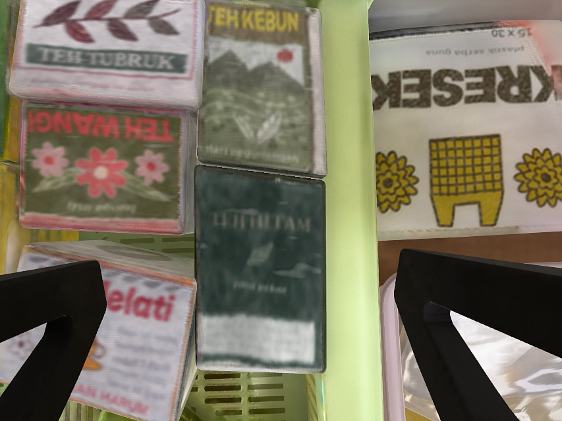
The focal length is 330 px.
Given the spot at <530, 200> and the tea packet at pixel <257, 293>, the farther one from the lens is the spot at <530, 200>.
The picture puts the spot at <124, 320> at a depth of 11.9cm.
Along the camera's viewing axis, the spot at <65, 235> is 16.4cm out.
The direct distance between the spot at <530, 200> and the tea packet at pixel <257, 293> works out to 17.0cm.
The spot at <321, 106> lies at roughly 13.3cm from the camera.
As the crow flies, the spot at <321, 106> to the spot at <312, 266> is 6.3cm.
